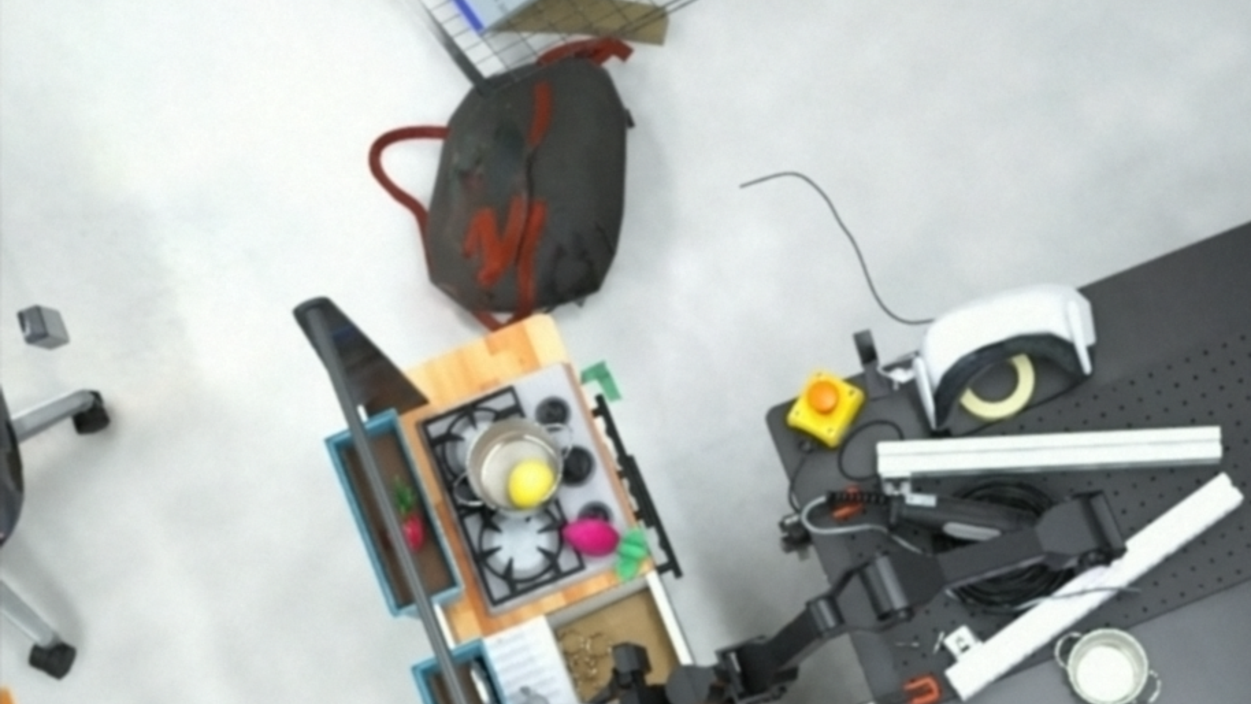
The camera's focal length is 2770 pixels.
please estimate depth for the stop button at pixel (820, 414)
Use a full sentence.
The z-distance from the camera to the stop button at pixel (820, 414) is 355 cm.
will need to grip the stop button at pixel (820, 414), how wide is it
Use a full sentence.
The estimated width of the stop button at pixel (820, 414) is 8 cm.
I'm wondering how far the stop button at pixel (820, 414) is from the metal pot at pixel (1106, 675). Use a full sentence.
The vector from the metal pot at pixel (1106, 675) to the stop button at pixel (820, 414) has a length of 49 cm.
